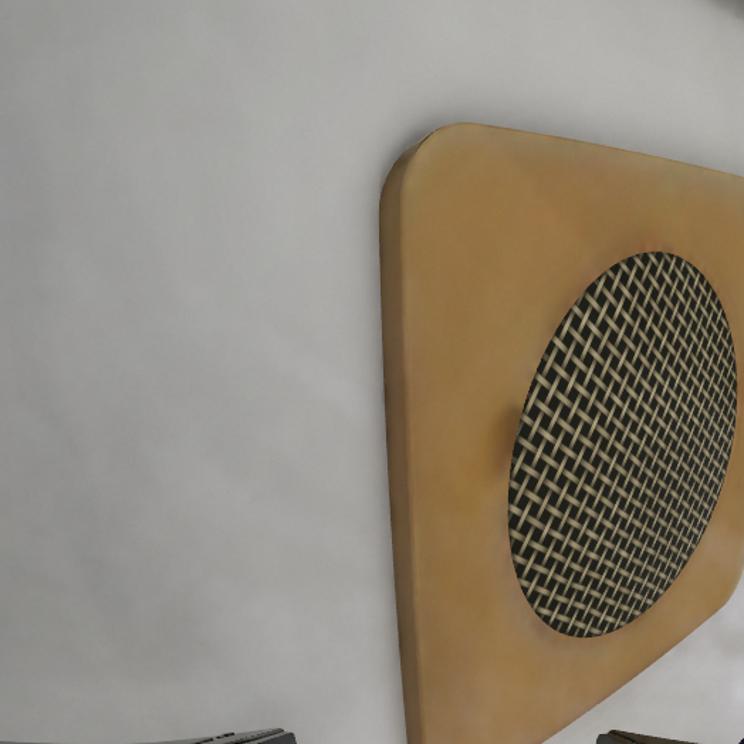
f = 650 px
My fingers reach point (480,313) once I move 0.2 inches right, 1.9 inches up and 2.1 inches forward.
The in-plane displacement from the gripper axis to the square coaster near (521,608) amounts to 0.6 inches right and 0.7 inches down.
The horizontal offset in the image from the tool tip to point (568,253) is 1.0 inches right.
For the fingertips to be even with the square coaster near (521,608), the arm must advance 2.2 inches.
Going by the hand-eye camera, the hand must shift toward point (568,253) up.
